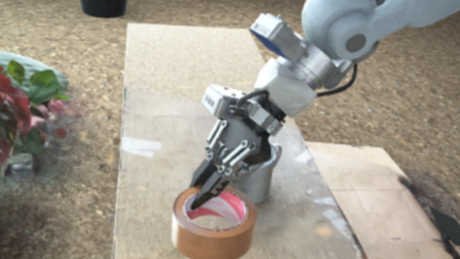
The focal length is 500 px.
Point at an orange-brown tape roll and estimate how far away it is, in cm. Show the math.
Pixel: (237, 207)
Opposite edges: (171, 221), (254, 227)
Span in pixels = sqrt((254 - 171)^2 + (227 - 221)^2) = 83 px
Real span ≈ 10.0 cm
Depth = focal length * real span / span in pixels = 500 * 10.0 / 83 = 60.2 cm
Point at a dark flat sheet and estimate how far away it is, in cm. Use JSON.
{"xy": [452, 233], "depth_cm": 125.5}
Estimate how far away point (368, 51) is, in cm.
64.3
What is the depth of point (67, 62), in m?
1.82
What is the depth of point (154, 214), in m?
0.77
